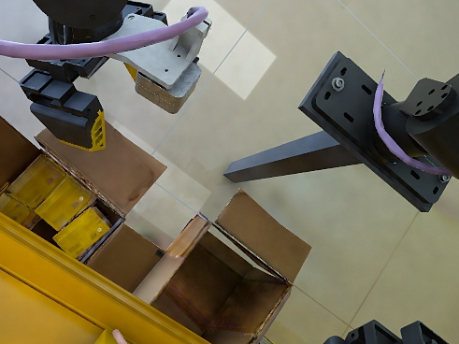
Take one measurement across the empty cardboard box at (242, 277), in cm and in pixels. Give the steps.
Actual size ~ 17.9 cm
Edge pixels: (178, 235), (284, 305)
Size in the image = sqrt((284 - 178)**2 + (305 - 235)**2) = 127 px
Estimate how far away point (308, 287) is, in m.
1.136
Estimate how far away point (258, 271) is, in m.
0.639
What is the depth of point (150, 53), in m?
0.291
